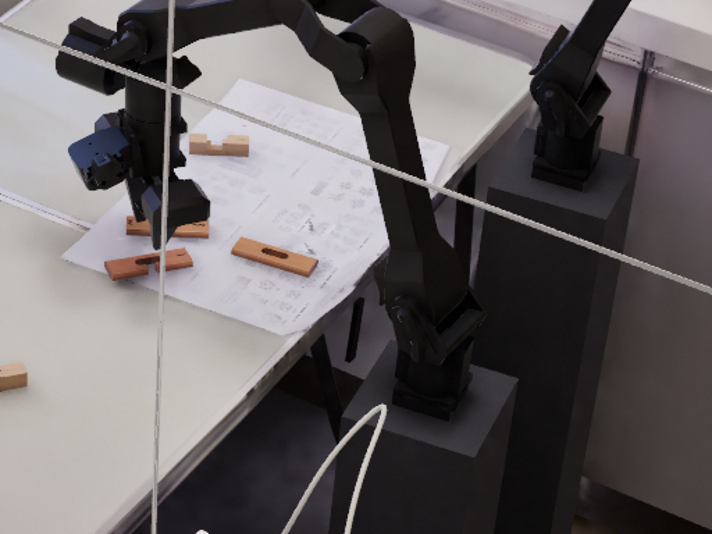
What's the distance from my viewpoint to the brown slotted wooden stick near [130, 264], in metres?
2.6
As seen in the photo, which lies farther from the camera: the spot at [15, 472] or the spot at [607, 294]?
spot at [607, 294]
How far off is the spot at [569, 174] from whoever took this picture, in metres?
2.9
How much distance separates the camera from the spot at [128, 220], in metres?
2.7
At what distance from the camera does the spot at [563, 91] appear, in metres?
2.8
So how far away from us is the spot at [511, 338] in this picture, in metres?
3.0
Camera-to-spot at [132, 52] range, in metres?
2.5
